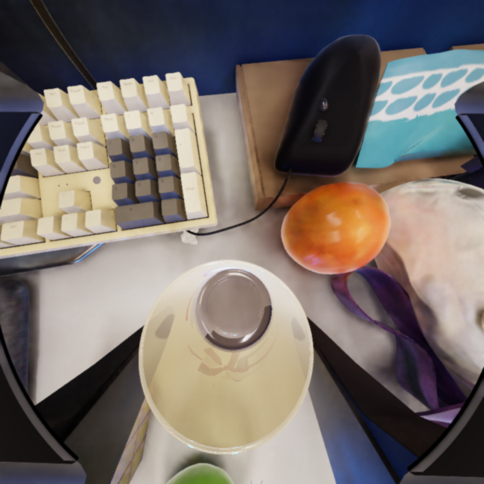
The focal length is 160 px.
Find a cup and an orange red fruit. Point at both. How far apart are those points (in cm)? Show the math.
Cup: at (239, 383), depth: about 9.9 cm
Orange red fruit: at (320, 244), depth: about 10.3 cm
Difference in the image plane: about 10.4 cm
Depth difference = 10.3 - 9.9 = 0.4 cm
Distance = sqrt(difference in the image plane^2 + depth difference^2) = sqrt(10.4^2 + 0.4^2) = 10.4 cm
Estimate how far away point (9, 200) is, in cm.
12.7
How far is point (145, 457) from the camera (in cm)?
13.4
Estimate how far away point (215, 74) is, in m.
0.185
